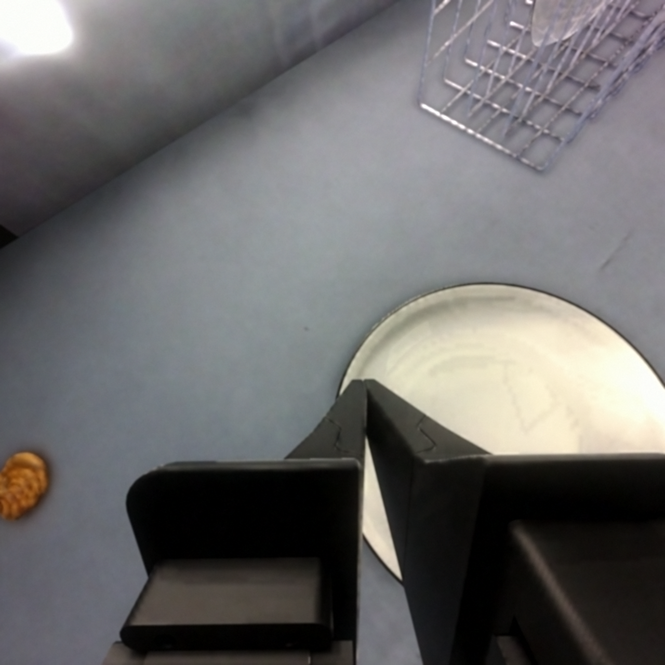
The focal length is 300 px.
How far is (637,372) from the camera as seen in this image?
0.530 feet

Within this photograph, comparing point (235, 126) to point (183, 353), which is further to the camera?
point (235, 126)

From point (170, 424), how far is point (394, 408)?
0.20 meters

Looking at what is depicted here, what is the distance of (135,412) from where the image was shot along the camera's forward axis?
22.7 cm

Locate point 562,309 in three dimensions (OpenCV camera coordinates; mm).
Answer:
(136, -13, 175)

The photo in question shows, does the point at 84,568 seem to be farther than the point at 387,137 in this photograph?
No

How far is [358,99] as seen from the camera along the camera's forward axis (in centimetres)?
27.3

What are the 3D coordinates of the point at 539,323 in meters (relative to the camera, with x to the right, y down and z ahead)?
(0.128, -0.005, 0.184)

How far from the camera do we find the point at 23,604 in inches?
8.02

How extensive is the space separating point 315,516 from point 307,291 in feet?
0.67

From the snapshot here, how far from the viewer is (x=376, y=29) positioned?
11.52 inches

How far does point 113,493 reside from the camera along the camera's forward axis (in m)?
0.21

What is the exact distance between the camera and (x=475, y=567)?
1.59 inches

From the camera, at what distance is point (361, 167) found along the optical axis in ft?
0.83

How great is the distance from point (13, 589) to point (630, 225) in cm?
50.1

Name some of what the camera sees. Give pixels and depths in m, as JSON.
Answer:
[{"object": "golden brown swirled pastry", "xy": [32, 484], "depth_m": 0.215}, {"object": "silver wire rack", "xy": [639, 53], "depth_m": 0.177}]

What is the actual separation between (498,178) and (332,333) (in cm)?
17.8

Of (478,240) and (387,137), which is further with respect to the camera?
(387,137)
